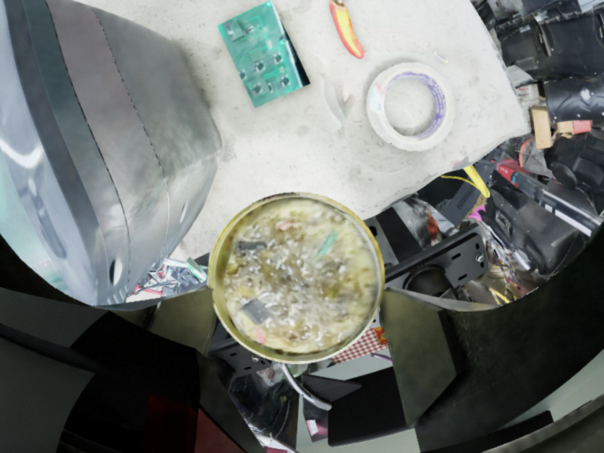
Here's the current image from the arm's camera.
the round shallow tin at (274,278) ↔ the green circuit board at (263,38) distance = 28 centimeters
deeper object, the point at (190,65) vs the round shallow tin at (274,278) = the point at (190,65)
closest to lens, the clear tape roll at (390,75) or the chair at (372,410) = the clear tape roll
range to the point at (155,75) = 20 centimeters
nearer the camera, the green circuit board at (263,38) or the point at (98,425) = the point at (98,425)
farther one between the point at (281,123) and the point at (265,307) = the point at (281,123)
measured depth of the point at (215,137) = 31 centimeters
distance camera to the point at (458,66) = 28 centimeters
